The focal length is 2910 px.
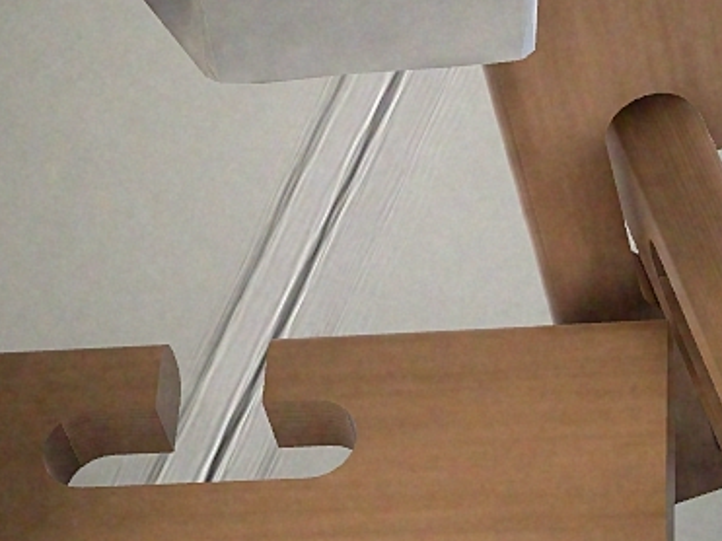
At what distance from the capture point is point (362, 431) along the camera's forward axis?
287 mm

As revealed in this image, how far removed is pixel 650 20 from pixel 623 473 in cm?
4.3

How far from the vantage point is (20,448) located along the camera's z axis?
0.293 metres

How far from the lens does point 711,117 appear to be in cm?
28.2

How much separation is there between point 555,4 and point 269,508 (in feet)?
0.187

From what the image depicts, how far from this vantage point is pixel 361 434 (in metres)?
0.286

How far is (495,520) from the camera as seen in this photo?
27.8 cm

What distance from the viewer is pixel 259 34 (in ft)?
0.690

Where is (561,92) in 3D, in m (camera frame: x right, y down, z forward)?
(0.019, -0.017, 0.275)

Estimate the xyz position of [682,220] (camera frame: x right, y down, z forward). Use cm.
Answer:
(3.0, -0.5, 27.1)

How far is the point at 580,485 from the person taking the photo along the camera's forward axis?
27.8 centimetres

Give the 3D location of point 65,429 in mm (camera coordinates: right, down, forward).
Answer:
(-30, 16, 295)

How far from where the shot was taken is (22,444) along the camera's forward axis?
29.3 cm

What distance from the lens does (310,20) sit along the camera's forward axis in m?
0.210

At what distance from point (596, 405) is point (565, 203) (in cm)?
2.0
